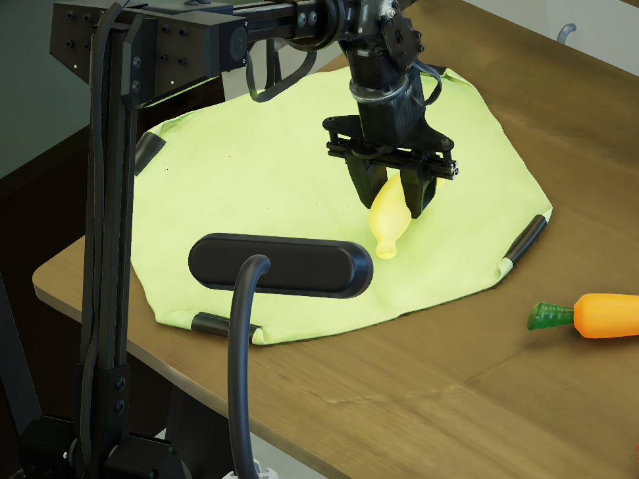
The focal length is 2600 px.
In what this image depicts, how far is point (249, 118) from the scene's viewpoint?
2004 mm

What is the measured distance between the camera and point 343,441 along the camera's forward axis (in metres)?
1.713

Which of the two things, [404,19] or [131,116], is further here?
[404,19]

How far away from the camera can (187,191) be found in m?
1.944

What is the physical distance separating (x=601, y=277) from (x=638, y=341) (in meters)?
0.073

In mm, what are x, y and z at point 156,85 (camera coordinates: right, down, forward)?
(-94, -89, 1494)

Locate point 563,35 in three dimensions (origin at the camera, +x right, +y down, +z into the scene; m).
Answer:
(0.278, -0.233, 2.960)

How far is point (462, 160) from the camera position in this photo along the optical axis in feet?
6.310

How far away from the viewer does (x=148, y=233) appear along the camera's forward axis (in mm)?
1912

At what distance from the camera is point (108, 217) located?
1.500m

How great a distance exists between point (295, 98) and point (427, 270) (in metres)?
0.244

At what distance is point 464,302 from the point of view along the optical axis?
180.3cm

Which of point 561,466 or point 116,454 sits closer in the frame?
point 116,454

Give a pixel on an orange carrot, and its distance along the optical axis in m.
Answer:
(591, 314), 1.734 m

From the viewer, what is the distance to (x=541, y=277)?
1811mm

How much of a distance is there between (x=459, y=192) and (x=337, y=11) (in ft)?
0.886

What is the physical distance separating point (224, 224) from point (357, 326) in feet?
0.531

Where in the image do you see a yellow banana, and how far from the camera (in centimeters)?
[396,219], 182.4 centimeters
